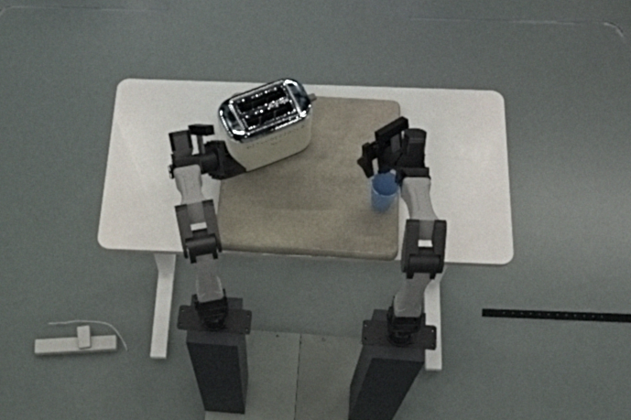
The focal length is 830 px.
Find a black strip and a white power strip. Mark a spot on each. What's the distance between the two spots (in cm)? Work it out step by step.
Black strip: pixel (614, 317), depth: about 307.8 cm
White power strip: pixel (56, 345), depth: about 305.1 cm
Difference across the image: about 205.7 cm
Depth difference = 307.8 - 305.1 = 2.7 cm
Straight-line distance = sqrt(difference across the image^2 + depth difference^2) = sqrt(205.7^2 + 2.7^2) = 205.7 cm
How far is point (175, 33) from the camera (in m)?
3.574
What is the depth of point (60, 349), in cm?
304.6
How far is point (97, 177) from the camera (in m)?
3.331
